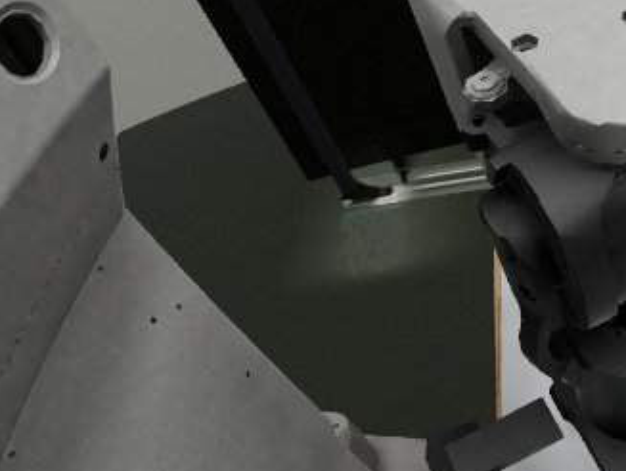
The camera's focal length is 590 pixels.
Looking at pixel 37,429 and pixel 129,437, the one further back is pixel 129,437.
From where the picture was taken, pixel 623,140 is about 0.118m away.
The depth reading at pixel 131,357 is 0.302m.
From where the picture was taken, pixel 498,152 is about 0.146m away.
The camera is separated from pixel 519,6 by 0.147m.
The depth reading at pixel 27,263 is 0.216m.
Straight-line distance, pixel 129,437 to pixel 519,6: 0.269m.
